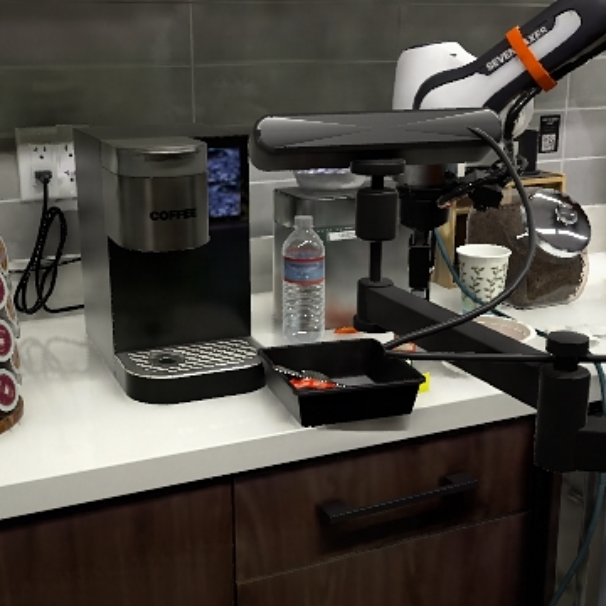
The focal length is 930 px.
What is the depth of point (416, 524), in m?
1.24
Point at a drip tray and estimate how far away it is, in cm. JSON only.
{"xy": [182, 384], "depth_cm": 119.8}
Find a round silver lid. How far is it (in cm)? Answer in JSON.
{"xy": [559, 216], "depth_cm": 154.4}
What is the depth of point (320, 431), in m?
1.14
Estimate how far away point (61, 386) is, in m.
1.27
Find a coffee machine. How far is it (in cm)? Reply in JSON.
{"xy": [186, 201], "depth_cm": 113.7}
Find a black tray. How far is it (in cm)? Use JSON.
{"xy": [369, 398], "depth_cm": 113.2}
